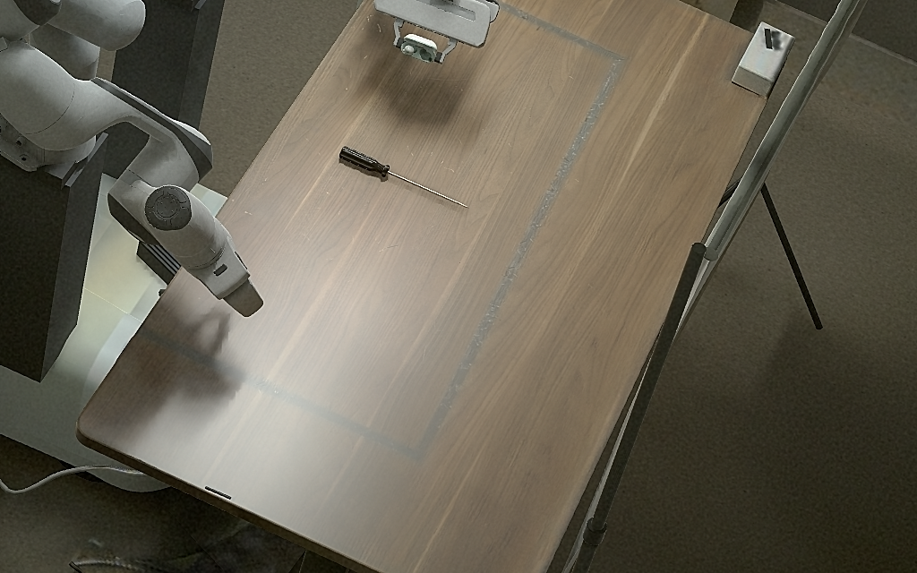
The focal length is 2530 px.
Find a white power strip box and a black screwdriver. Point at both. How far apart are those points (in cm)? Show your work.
White power strip box: at (763, 48), depth ≈ 465.5 cm
Black screwdriver: at (355, 156), depth ≈ 429.0 cm
Gap in the image plane ≈ 76.5 cm
Depth gap = 465.5 − 429.0 = 36.5 cm
Straight-line distance = √(gap in the image plane² + depth gap²) = √(76.5² + 36.5²) = 84.8 cm
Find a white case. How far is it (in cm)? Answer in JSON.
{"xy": [424, 55], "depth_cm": 431.2}
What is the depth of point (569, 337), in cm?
415.9
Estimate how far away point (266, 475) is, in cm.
384.3
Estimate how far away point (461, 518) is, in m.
3.871
